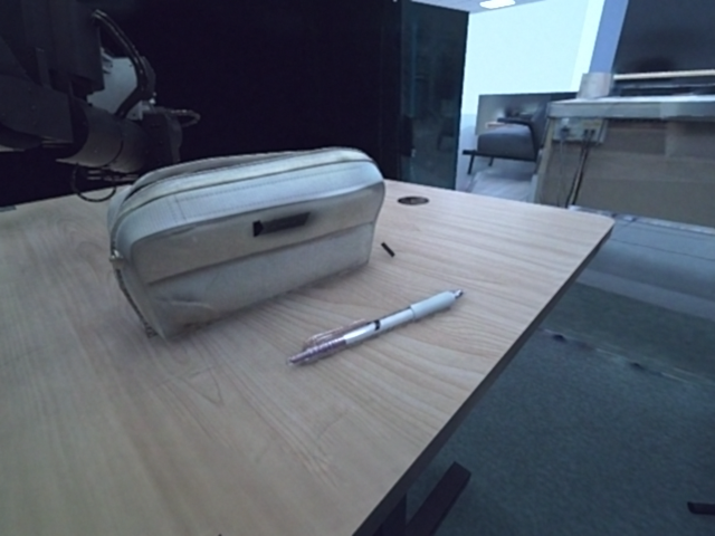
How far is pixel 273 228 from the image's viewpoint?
0.24 meters

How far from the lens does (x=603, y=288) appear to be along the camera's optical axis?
1.45 meters

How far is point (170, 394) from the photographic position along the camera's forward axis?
20.5 cm

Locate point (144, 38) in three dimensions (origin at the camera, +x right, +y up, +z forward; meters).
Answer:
(-0.828, 0.893, 1.349)

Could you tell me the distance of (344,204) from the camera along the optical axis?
0.880 ft

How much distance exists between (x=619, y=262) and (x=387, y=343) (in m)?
1.86

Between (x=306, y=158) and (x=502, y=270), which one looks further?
(x=502, y=270)

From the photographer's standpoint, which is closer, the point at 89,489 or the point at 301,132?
the point at 89,489

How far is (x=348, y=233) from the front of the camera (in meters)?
0.29

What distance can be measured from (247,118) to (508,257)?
5.344ft

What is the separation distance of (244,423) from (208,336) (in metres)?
0.09

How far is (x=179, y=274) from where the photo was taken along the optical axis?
0.731ft

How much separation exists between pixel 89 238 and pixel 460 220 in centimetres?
48.1

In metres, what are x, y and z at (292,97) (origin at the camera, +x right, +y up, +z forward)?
(-0.331, 0.863, 1.755)

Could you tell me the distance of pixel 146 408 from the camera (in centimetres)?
19.6

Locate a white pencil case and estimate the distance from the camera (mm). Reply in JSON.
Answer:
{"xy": [293, 226], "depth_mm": 251}

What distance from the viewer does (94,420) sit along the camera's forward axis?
0.19m
